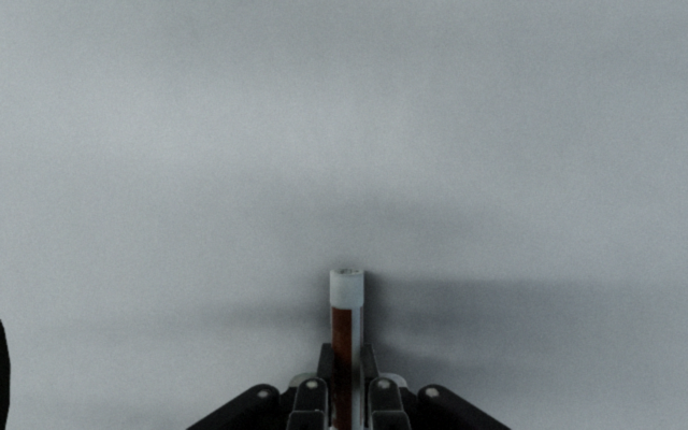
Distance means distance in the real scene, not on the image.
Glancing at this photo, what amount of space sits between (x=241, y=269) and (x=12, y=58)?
17.6 centimetres

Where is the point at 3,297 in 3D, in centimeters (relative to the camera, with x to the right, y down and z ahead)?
(-19.8, 4.8, 17.5)

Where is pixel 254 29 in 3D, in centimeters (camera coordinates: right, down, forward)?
(-5.1, -10.6, 17.1)

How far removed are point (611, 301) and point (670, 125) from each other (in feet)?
0.355

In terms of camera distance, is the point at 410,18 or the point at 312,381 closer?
the point at 312,381

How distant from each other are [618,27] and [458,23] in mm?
92

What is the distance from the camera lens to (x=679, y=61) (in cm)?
17.3

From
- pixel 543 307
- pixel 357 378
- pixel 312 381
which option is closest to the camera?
pixel 312 381

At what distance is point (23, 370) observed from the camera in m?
0.177

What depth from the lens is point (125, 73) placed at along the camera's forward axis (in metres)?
0.171

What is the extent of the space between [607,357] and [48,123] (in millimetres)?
354

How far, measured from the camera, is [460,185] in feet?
0.573

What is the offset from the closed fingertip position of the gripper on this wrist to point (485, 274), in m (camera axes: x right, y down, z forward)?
(0.082, -0.046, 0.009)

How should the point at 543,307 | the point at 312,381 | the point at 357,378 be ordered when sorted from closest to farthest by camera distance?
1. the point at 312,381
2. the point at 357,378
3. the point at 543,307

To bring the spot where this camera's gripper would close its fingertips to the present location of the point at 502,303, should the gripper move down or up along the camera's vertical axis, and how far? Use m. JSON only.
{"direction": "up", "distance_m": 0.029}

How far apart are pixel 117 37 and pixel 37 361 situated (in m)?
0.195

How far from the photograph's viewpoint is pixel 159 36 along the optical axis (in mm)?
170

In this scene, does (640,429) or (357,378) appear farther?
(640,429)

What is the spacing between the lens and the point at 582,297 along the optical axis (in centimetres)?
17.8

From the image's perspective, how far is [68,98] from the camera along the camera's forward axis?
0.562 ft

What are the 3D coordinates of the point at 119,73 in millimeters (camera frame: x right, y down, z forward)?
(-128, -81, 171)

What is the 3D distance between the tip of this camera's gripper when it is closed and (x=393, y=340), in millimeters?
31

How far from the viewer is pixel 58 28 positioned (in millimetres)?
170

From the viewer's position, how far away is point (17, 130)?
172 millimetres

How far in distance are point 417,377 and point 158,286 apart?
16.2 cm

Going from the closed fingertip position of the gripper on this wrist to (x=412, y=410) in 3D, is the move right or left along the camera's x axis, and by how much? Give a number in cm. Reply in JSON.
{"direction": "right", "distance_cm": 2.5}
